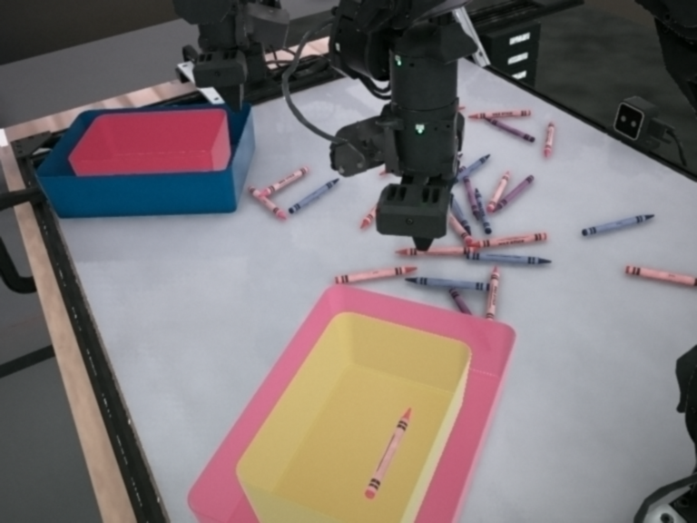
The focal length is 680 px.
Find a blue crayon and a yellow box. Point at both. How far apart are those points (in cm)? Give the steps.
Blue crayon: at (469, 254), depth ≈ 77.2 cm
Yellow box: at (356, 417), depth ≈ 60.4 cm
Difference across the image ≈ 19.6 cm
Depth difference = 77.2 − 60.4 = 16.8 cm
Straight-line distance = √(difference across the image² + depth difference²) = √(19.6² + 16.8²) = 25.8 cm
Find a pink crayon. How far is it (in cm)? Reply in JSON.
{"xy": [397, 433], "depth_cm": 57.9}
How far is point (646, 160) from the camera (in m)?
0.907
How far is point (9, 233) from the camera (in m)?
2.245
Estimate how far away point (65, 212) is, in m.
0.895
